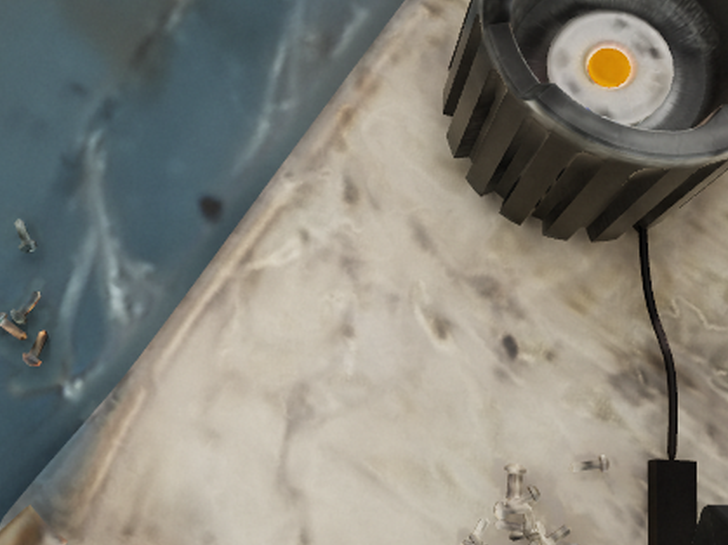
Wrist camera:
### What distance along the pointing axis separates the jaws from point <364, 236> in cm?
Close to 12.5 cm.

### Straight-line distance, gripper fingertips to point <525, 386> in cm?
Around 12.4 cm to point <525, 386>.

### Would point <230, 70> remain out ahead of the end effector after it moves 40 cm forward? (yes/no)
no

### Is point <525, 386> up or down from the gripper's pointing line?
Shift down.

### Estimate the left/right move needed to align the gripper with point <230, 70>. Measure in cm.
For point <230, 70>: 2.2 cm left.

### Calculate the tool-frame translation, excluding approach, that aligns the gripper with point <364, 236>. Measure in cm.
The gripper should go 0.9 cm right and 2.9 cm down.

